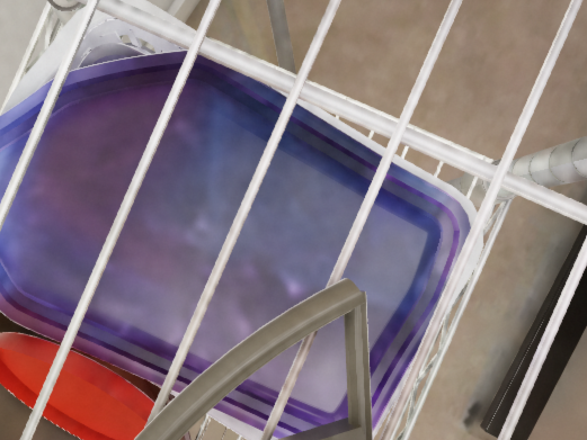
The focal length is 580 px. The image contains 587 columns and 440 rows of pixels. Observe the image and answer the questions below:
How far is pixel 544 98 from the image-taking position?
119.7 centimetres

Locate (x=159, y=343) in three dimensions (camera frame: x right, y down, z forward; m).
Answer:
(-0.077, 0.071, 0.327)

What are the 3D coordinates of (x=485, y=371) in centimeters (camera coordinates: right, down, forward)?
(37.4, 30.2, 116.8)

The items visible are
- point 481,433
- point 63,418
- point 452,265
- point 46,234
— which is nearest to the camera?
point 46,234

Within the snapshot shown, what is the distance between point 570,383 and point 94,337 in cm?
110.2

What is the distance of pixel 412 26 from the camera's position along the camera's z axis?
3.882 feet

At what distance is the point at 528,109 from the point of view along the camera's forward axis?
0.166 metres

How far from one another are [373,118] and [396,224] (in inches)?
7.18

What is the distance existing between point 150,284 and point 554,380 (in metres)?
0.994

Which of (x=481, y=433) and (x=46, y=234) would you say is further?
(x=481, y=433)

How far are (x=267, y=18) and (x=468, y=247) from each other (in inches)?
42.57

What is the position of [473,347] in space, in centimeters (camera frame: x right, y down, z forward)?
(35.2, 25.3, 116.8)

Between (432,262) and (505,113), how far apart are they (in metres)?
0.935

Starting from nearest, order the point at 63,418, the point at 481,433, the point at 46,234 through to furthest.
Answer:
the point at 46,234, the point at 63,418, the point at 481,433

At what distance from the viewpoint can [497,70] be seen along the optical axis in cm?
119.2

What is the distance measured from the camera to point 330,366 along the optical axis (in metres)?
0.334

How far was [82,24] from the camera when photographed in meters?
0.156

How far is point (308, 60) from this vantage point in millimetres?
161

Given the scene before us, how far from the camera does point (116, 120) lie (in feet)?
1.083

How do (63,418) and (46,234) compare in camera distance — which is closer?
(46,234)

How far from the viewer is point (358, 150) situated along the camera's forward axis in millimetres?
348

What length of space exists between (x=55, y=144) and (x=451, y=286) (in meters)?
0.250

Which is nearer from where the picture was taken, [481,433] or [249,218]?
[249,218]
